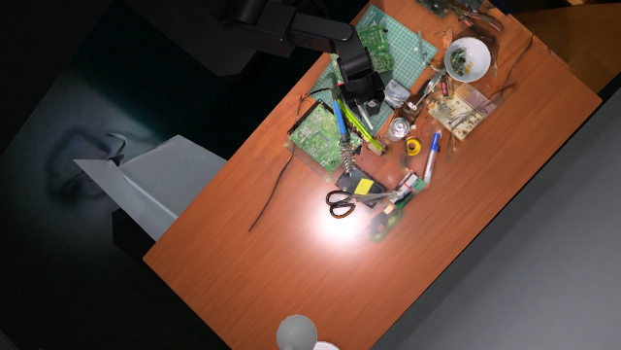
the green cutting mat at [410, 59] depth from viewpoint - 1.26 m
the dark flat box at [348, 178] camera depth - 1.27 m
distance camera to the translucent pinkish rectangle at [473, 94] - 1.25 m
